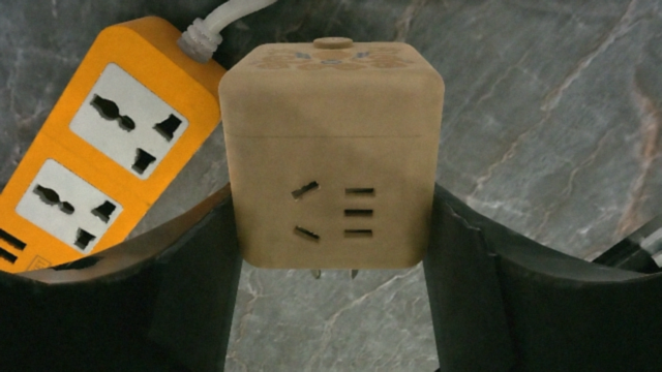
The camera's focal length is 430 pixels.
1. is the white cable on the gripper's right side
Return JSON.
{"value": false}
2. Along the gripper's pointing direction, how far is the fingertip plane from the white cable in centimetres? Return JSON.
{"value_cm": 5.6}
